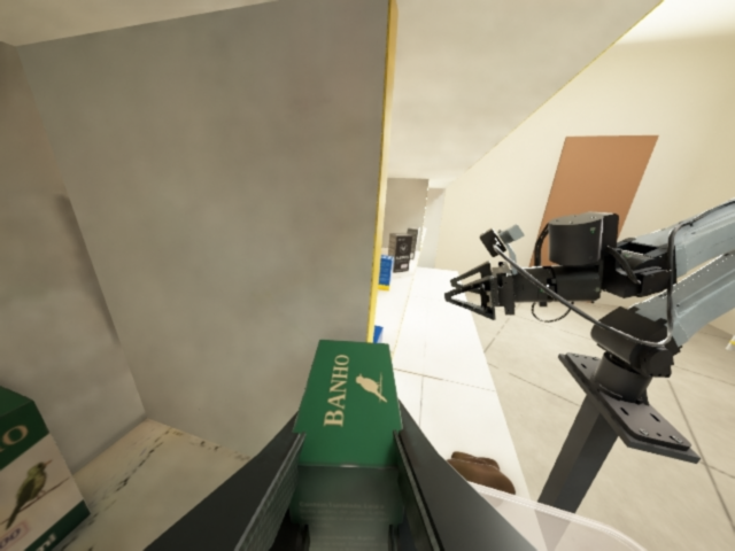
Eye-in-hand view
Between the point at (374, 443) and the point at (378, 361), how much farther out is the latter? 3.1 cm
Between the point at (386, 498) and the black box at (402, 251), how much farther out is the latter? 61.3 cm
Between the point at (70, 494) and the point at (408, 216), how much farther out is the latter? 80.5 cm
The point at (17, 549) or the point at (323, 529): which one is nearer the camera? the point at (323, 529)
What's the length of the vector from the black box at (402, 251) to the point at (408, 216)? 33.4 cm
